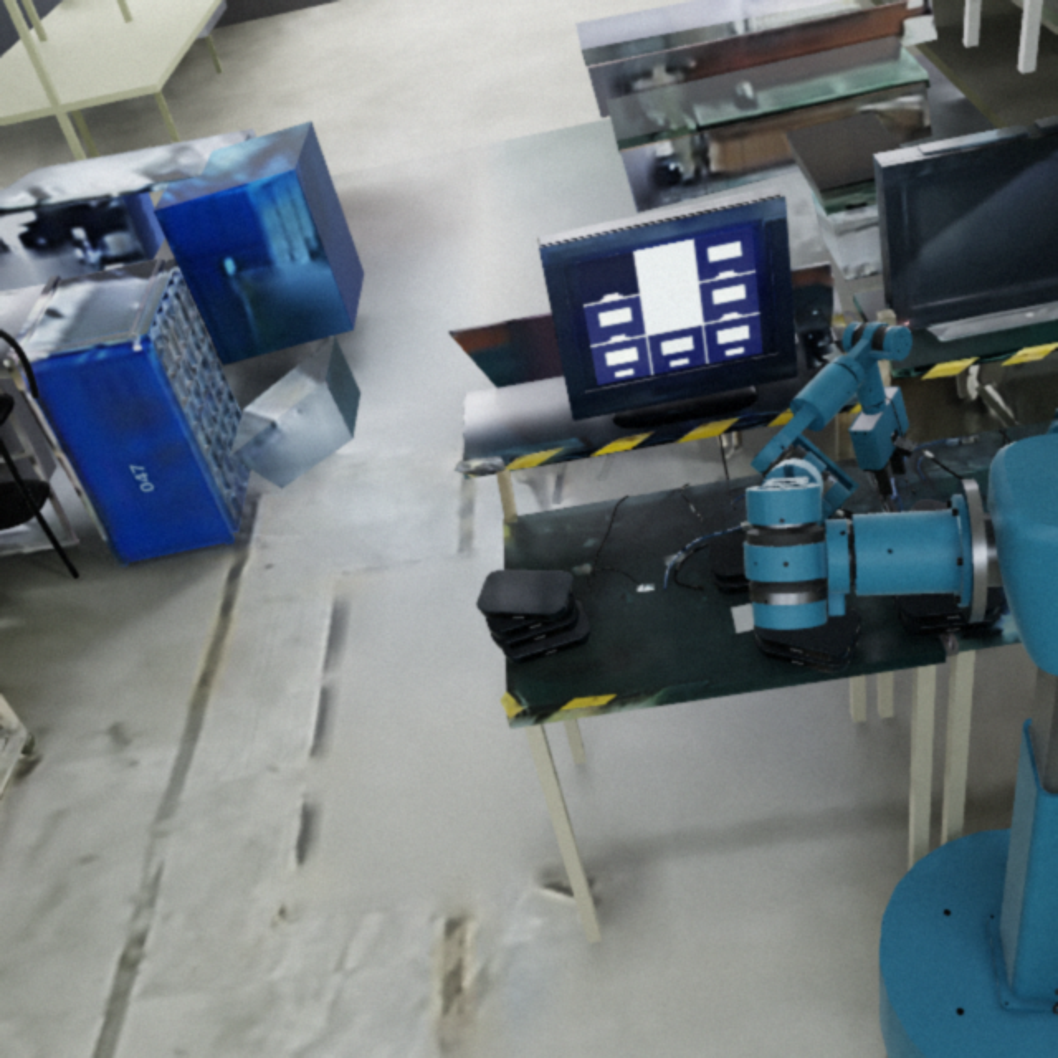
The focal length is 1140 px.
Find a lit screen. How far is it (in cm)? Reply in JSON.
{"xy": [652, 343], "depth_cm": 223.8}
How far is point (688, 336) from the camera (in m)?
2.234
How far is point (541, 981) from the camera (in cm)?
241.5
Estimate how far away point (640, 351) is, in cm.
224.7
